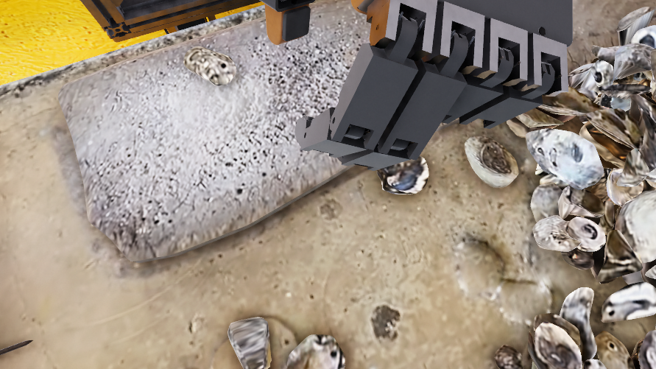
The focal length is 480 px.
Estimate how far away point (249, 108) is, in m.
0.421
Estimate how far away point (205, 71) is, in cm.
41.1
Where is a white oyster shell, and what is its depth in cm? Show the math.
Pixel: (551, 143)
Edges: (526, 133), (602, 176)
Size in pixels = sqrt((602 - 526)**2 + (176 - 133)**2) = 87 px
Real size ~ 7.5 cm
Depth = focal length * real size / size in pixels = 480 * 7.5 / 87 = 41.4 cm
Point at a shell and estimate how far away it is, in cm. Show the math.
Pixel: (626, 302)
Edges: (626, 285), (631, 318)
Size in pixels = sqrt((631 - 626)**2 + (318 - 285)**2) = 33 px
Real size ~ 2.9 cm
Depth = focal length * real size / size in pixels = 480 * 2.9 / 33 = 42.2 cm
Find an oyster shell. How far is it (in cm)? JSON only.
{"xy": [562, 349], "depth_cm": 38.0}
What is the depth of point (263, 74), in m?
0.430
